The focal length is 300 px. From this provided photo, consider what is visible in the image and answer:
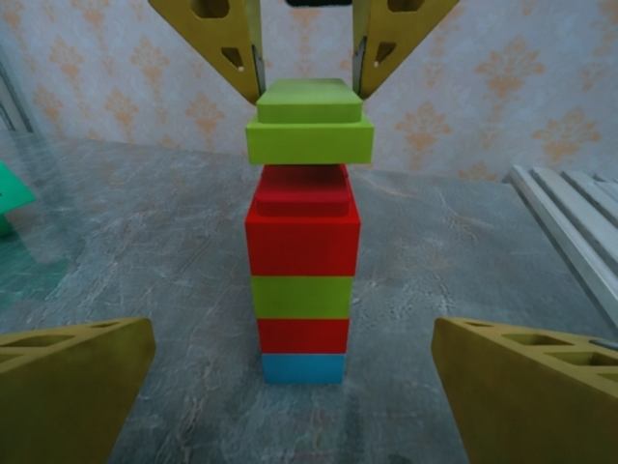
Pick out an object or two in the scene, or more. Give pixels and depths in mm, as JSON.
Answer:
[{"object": "small red toy brick", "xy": [325, 218], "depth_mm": 83}, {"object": "green toy brick", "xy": [327, 299], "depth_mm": 97}, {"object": "blue toy brick", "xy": [317, 363], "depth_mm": 115}]

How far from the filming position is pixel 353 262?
3.48 inches

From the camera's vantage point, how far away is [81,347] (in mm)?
64

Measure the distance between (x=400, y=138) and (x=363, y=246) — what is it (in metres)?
0.213

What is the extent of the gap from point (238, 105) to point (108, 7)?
0.197 m

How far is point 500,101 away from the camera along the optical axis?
1.040 feet

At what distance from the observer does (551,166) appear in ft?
1.095

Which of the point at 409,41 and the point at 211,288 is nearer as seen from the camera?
the point at 409,41

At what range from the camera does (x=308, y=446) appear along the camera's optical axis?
104 mm

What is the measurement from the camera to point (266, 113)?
7.4 cm

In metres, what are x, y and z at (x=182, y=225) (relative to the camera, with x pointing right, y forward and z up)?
(-0.094, 0.226, 0.005)

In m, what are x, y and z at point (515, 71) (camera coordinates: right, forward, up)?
(0.205, 0.301, 0.160)

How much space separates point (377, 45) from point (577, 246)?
21.7 cm

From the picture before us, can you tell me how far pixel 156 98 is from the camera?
1.401 ft

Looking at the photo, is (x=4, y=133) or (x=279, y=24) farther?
(x=4, y=133)

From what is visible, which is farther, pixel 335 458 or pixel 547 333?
pixel 335 458

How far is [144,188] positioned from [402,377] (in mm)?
265

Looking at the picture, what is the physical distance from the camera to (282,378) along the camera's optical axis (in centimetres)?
12.1
